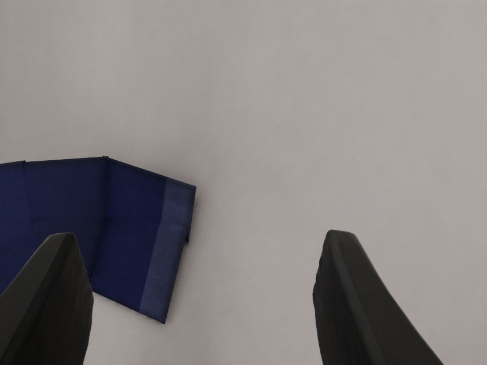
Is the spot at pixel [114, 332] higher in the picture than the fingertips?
no
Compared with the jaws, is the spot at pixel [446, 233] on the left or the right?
right
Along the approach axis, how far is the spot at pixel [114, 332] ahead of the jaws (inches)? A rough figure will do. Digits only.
7
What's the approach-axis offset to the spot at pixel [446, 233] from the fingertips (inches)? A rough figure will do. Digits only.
6
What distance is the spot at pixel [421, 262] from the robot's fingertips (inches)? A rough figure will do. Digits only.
10
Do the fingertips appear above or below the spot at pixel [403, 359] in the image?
above
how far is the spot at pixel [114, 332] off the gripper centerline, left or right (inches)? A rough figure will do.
left: 3
